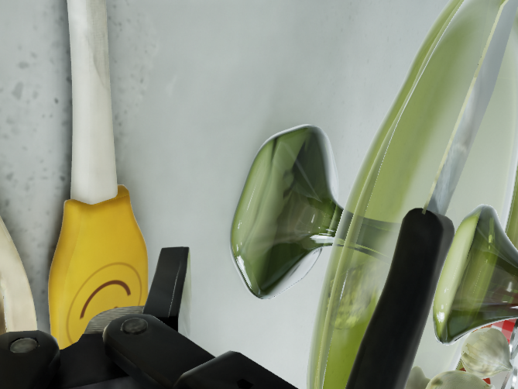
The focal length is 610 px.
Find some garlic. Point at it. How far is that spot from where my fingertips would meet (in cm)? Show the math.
Where the fingertips would meet: pixel (351, 258), depth: about 16.9 cm
Garlic: pixel (485, 345), depth: about 40.8 cm
Ahead = object depth - fingertip depth = 40.8 - 16.9 = 23.9 cm
Right of the fingertips: about 14.2 cm
Down from the fingertips: about 7.2 cm
Straight-line distance = sqrt(ahead^2 + right^2 + down^2) = sqrt(23.9^2 + 14.2^2 + 7.2^2) = 28.7 cm
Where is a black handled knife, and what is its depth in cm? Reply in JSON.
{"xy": [401, 319], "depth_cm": 25.0}
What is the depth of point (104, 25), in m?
0.233
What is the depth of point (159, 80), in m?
0.286
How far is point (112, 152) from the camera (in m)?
0.255
